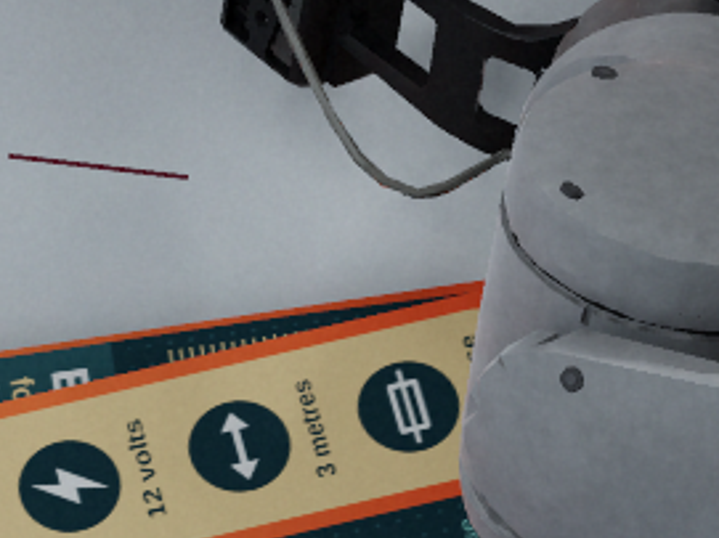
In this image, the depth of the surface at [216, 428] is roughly 1.58 metres.
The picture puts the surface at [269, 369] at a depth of 1.59 metres.
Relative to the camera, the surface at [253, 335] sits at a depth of 1.60 metres.
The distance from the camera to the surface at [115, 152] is 1.64 metres.
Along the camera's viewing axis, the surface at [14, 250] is 1.62 metres out.
